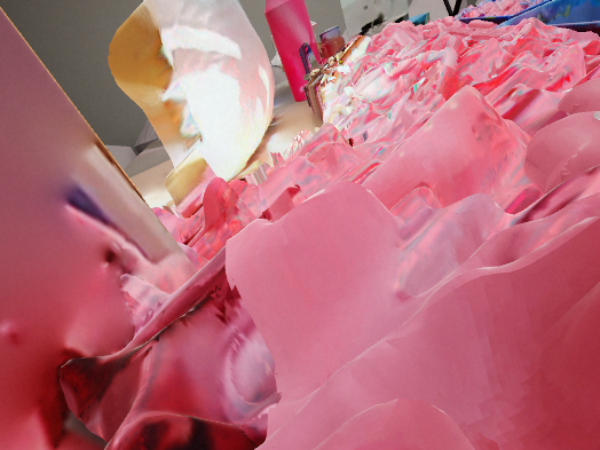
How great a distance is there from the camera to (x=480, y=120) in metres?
0.187

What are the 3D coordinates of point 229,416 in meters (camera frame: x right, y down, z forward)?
(-0.032, 0.087, 0.127)

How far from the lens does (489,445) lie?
104 mm

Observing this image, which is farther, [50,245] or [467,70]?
[467,70]

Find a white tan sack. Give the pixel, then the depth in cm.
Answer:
(214, 52), 59.9 cm

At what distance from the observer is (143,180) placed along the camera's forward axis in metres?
1.006

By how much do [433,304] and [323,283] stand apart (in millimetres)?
54

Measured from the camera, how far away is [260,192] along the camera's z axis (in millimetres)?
361

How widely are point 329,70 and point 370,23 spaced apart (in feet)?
2.190

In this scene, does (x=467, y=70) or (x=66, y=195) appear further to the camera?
(x=467, y=70)

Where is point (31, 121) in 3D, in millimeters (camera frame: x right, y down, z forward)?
(-131, -50, 140)

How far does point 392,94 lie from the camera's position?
50.3 cm

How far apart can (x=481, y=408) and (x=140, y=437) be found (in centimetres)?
12.1

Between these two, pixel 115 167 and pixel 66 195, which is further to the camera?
pixel 115 167

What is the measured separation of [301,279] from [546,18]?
0.799 m

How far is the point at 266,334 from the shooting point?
5.70 inches

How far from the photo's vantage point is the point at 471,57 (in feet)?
1.404

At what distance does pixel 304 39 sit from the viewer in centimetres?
95.6
